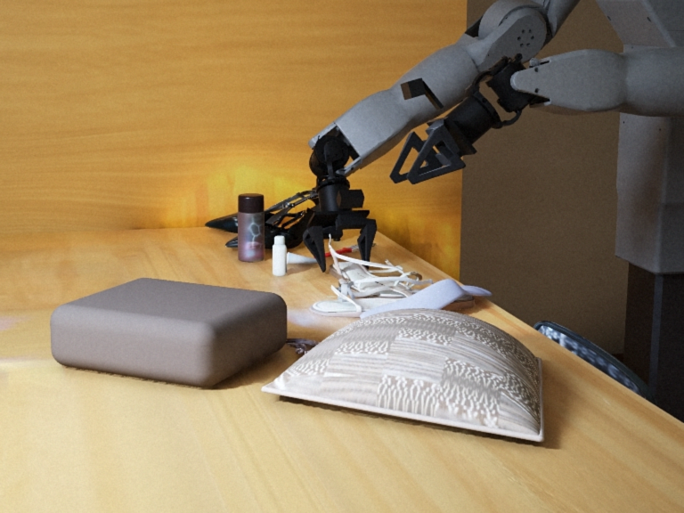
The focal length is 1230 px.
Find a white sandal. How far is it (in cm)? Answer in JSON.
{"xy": [353, 272], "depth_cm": 210.9}
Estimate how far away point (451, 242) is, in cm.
278.6
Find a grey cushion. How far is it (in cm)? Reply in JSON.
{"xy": [480, 366], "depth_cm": 139.6}
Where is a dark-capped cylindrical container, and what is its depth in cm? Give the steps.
Position in the image: (247, 250)
Edges: (251, 213), (251, 262)
Span in pixels = 262 - 213 = 49 px
Actual span ≈ 9.2 cm
Depth = focal length * actual span / span in pixels = 1230 * 9.2 / 49 = 230.9 cm
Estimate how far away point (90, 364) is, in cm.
155.9
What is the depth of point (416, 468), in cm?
125.5
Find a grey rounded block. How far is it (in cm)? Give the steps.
Position in the image: (194, 318)
Edges: (50, 318), (283, 345)
Span in pixels = sqrt((283 - 50)^2 + (345 - 318)^2) = 235 px
Actual span ≈ 30.6 cm
Depth = focal length * actual span / span in pixels = 1230 * 30.6 / 235 = 160.2 cm
